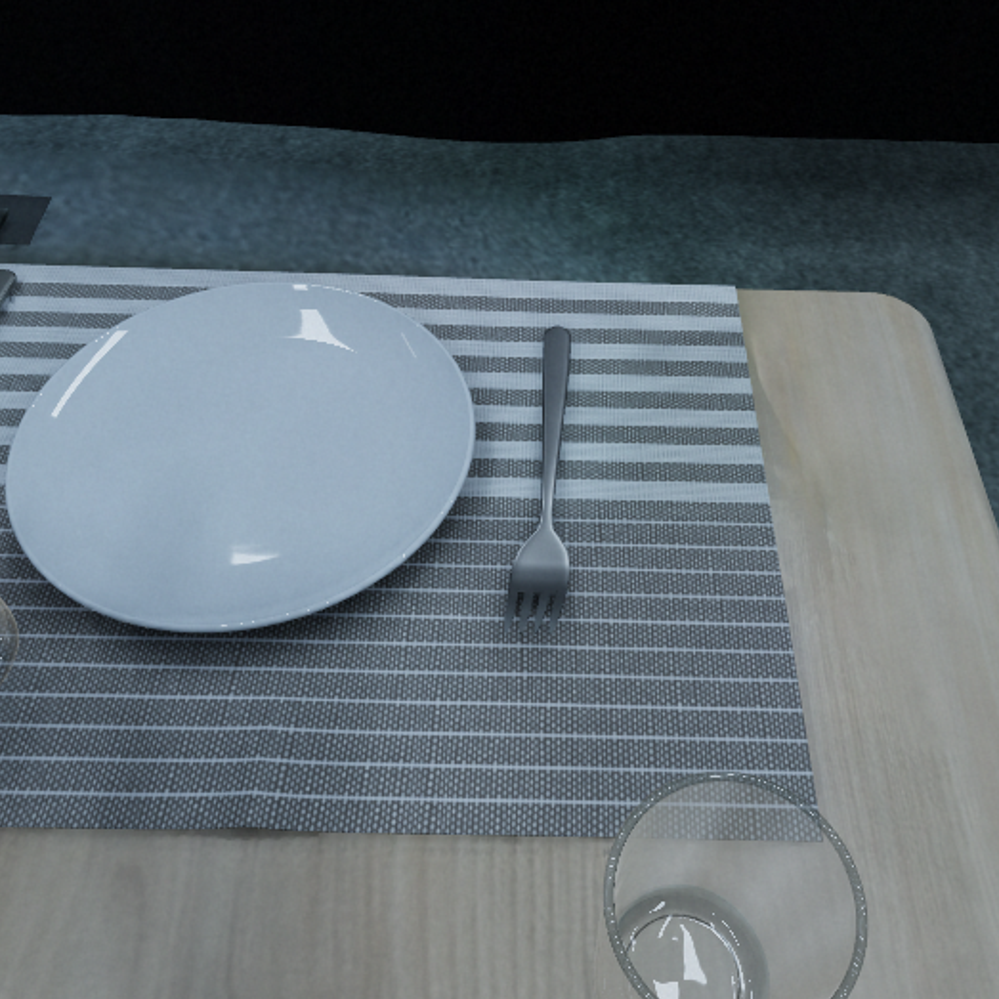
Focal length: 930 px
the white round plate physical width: 20.2 cm
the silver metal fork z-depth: 39.8 cm
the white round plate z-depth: 42.8 cm
